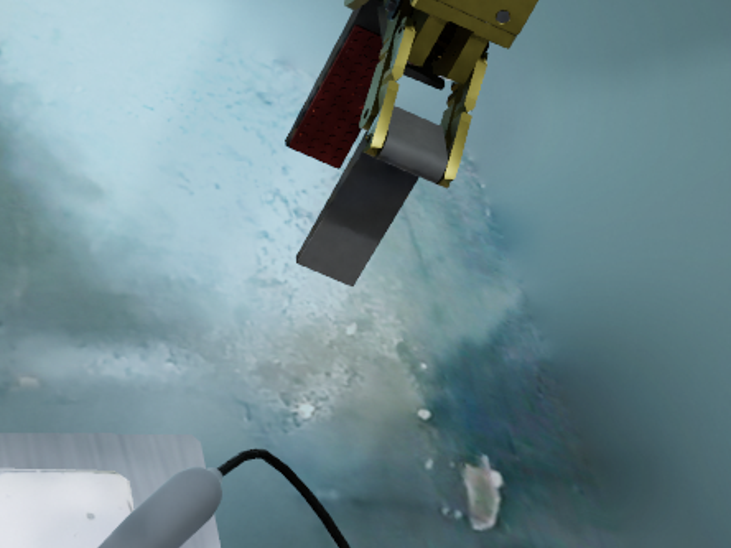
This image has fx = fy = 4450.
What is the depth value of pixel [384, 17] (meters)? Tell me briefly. Roughly 1.63 meters.
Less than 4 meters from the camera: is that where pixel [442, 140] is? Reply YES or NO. YES.
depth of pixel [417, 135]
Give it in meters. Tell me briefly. Approximately 1.56 meters.
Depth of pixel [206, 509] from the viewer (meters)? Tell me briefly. It's roughly 1.84 meters from the lens.
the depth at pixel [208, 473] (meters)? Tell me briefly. 1.85 meters from the camera.
